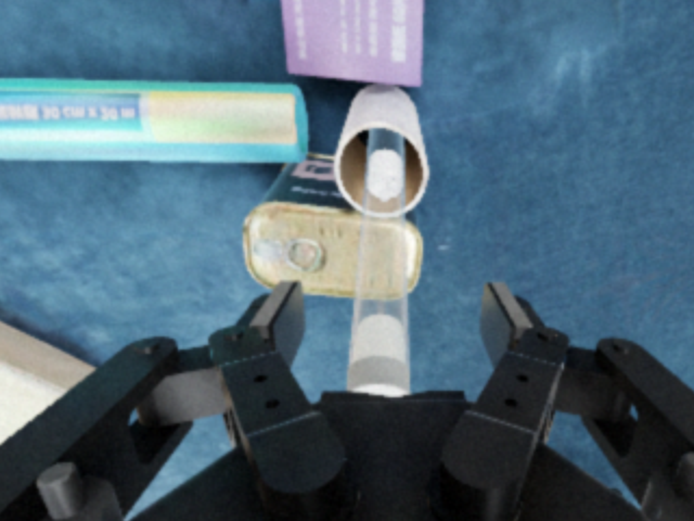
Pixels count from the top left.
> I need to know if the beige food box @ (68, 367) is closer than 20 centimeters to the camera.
no
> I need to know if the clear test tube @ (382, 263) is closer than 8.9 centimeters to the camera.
no
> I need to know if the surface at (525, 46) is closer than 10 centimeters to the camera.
no
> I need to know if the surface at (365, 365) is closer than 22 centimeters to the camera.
yes
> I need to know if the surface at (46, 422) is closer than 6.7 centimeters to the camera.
no
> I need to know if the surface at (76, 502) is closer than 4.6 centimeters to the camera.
no
